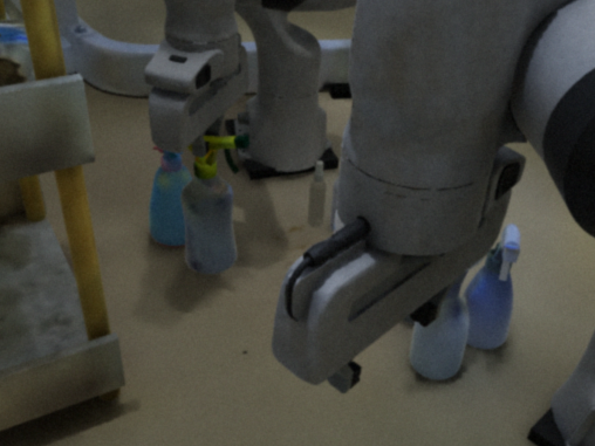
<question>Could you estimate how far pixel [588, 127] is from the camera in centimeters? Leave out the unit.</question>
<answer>29.6</answer>
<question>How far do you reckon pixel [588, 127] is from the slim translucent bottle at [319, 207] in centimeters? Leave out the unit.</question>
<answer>86.8</answer>
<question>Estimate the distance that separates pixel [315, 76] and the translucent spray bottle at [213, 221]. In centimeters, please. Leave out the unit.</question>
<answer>38.3</answer>
